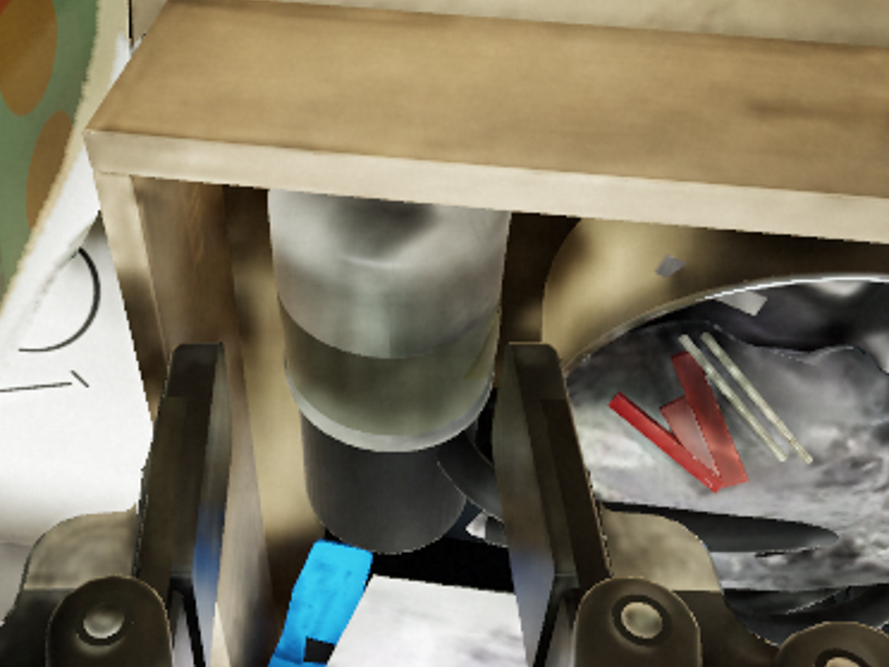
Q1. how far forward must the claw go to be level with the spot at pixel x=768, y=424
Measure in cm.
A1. 0.7 cm.

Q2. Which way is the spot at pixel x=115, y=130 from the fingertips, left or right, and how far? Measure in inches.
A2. Estimate: 1.2 in to the left.

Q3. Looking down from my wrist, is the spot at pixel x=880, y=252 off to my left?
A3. nope

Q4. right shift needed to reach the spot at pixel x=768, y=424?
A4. yep

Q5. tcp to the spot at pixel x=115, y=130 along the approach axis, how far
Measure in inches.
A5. Looks like 0.4 in.

